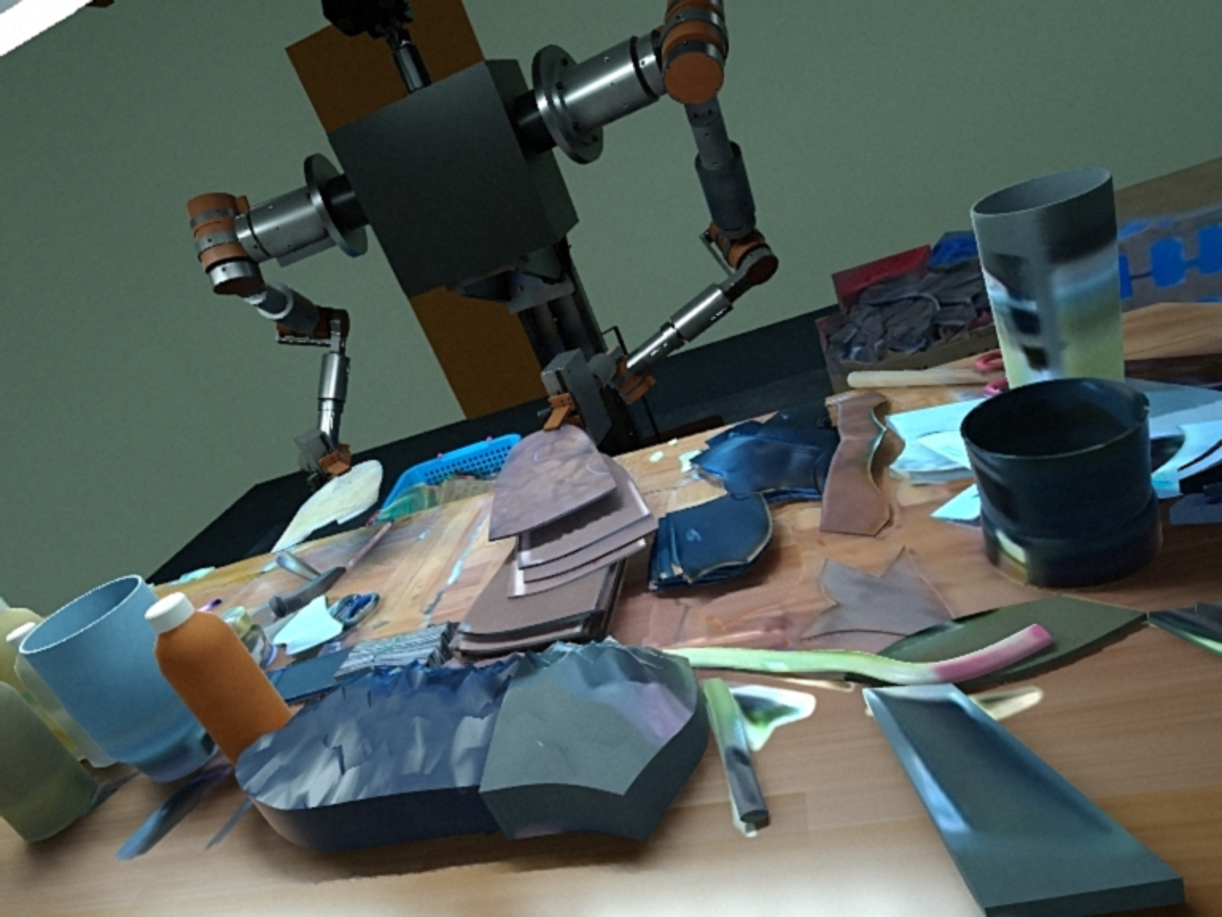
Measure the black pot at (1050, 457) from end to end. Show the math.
Actual span ≈ 18.5 cm
Edges: (1051, 380), (1071, 588)
Apparent span = sqrt((1071 - 1051)^2 + (588 - 380)^2) = 209 px
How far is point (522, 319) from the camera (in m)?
1.56
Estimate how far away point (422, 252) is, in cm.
126.1
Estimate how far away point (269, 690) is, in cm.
83.7
